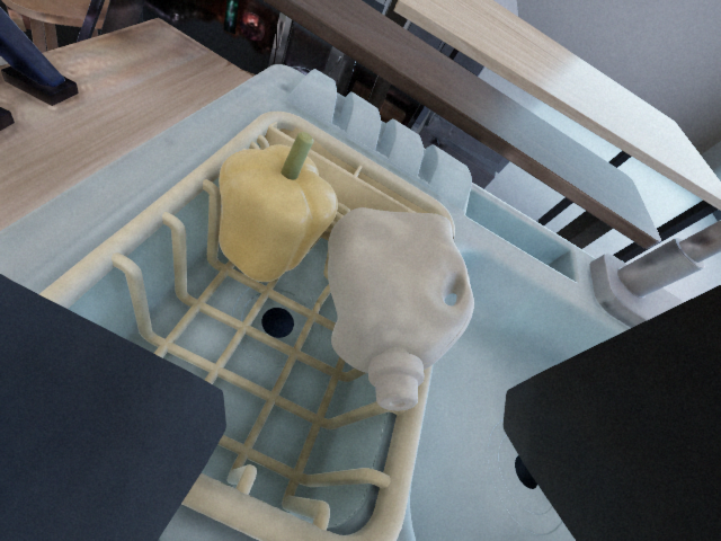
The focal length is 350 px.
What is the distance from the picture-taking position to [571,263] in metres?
0.263

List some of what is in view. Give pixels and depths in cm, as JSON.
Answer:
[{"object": "white bottle", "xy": [367, 280], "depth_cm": 13.6}, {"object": "yellow bell pepper", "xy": [279, 215], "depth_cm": 14.2}, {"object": "blue clamp", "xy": [24, 52], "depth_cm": 22.5}, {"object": "yellow dish rack", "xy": [364, 189], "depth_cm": 20.2}]

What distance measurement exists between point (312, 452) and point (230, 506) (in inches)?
3.00

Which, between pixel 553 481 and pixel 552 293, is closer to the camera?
pixel 553 481

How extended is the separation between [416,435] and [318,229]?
9.2 centimetres

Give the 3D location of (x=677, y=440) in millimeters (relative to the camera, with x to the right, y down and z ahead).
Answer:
(40, 21, 45)

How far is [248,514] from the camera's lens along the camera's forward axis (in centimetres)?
9.5

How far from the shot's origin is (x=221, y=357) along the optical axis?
166 mm

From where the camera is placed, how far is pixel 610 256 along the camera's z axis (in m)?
0.265

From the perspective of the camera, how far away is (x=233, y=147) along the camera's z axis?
0.170 metres

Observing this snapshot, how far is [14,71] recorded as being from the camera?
0.237m

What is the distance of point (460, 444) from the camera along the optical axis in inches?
8.01

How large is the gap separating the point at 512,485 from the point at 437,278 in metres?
0.147

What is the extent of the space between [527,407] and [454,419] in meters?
0.143

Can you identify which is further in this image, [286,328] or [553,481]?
[286,328]

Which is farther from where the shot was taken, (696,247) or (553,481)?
(696,247)

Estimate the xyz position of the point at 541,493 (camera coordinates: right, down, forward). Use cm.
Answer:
(10.8, 13.3, 21.0)

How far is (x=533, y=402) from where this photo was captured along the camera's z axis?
3.07 inches
